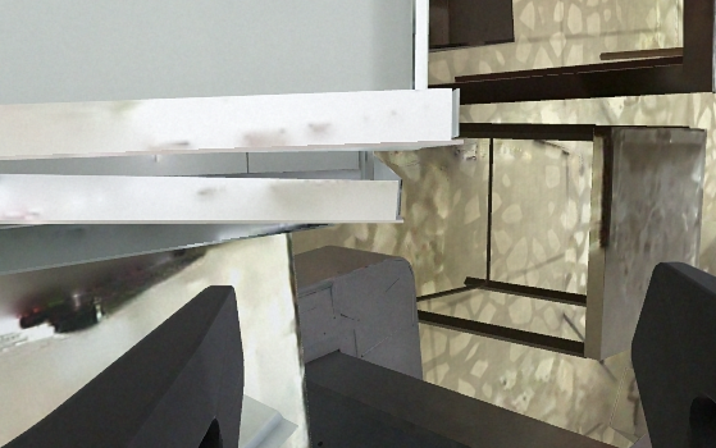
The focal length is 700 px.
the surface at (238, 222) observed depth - 210 mm
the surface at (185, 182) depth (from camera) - 204 mm
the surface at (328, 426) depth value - 1028 mm
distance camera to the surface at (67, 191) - 194 mm
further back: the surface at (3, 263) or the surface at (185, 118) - the surface at (3, 263)
